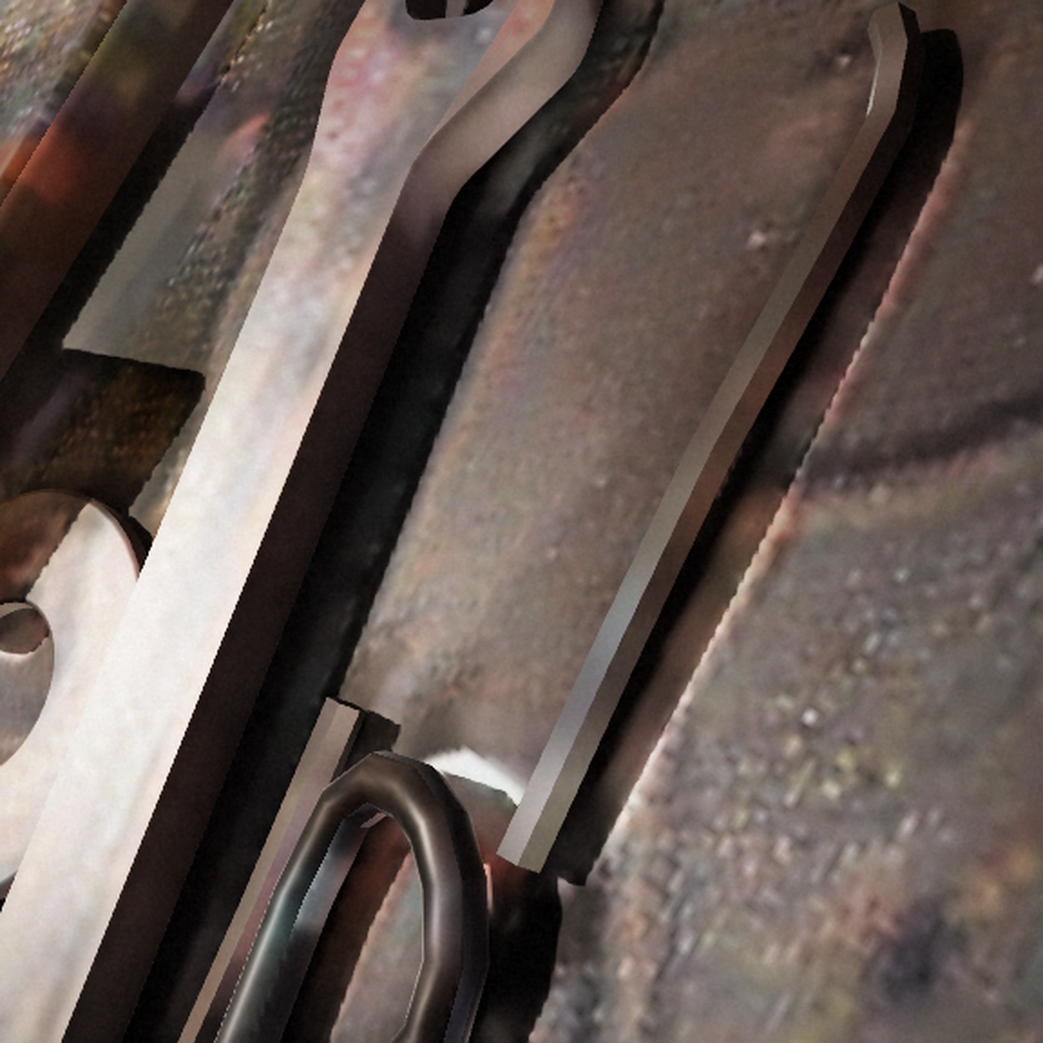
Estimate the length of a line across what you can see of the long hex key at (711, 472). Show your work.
True size ≈ 13.4 cm
Opposite edges: (533, 870), (916, 17)
Size in pixels = √((916 - 533)² + (870 - 17)²) = 935 px
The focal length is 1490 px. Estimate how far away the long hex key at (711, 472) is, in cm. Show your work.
Depth = focal length × true size / size in pixels = 1490 × 13.4 / 935 = 21.4 cm
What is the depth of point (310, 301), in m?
0.251
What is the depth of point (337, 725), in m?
0.229
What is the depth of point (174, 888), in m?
0.238
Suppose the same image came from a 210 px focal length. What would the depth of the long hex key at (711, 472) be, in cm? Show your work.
Depth = focal length × true size / size in pixels = 210 × 13.4 / 935 = 3.0 cm
